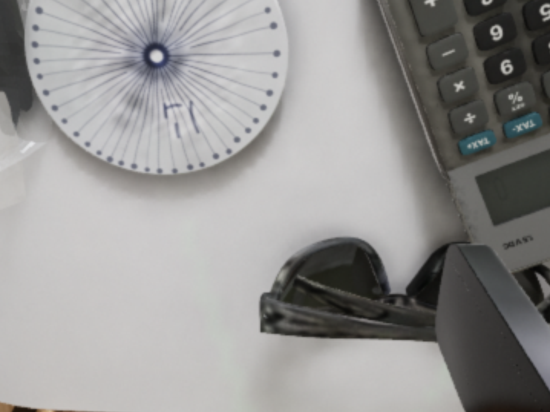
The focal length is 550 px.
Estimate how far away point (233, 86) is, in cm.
21.8
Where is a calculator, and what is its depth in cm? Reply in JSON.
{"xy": [504, 31], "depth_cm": 19.9}
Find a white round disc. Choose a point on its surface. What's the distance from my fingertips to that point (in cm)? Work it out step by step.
Where the fingertips would meet: pixel (202, 245), depth ≈ 11.0 cm
White round disc: pixel (111, 55), depth ≈ 21.3 cm
Forward = object depth − fingertip depth = 21.3 − 11.0 = 10.3 cm
Right of the fingertips ≈ -4.2 cm
Down from the fingertips ≈ -5.3 cm
Straight-line distance = √(forward² + right² + down²) = √(10.3² + (-4.2)² + (-5.3)²) = 12.3 cm
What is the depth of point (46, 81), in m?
0.218
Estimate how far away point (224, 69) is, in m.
0.215
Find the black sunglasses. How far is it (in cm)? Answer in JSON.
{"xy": [330, 302], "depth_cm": 21.2}
